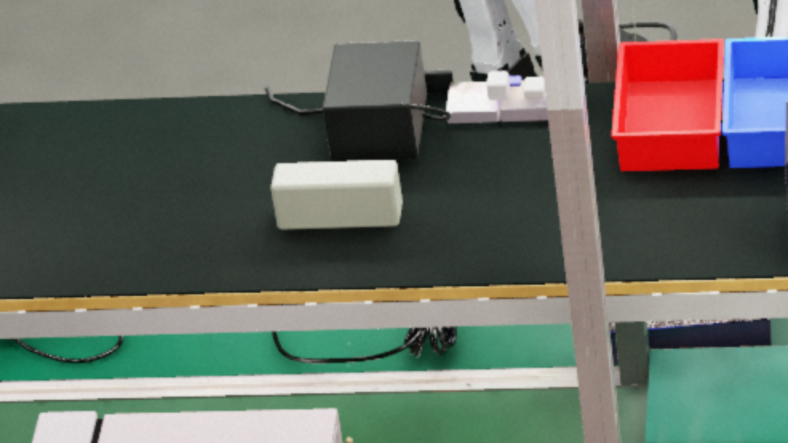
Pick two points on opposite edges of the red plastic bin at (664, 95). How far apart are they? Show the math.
Physical span ~ 13.1 cm
Edge pixels: (613, 104), (722, 104)
Span in the image = 722 - 613 = 109 px
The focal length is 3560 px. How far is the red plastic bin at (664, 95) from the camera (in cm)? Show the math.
Depth = focal length * physical span / span in the image = 3560 * 13.1 / 109 = 427.9 cm
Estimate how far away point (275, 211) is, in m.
4.249
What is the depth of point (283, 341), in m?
4.904
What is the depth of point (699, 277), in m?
4.123
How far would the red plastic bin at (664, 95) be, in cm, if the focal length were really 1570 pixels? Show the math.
Depth = focal length * physical span / span in the image = 1570 * 13.1 / 109 = 188.7 cm
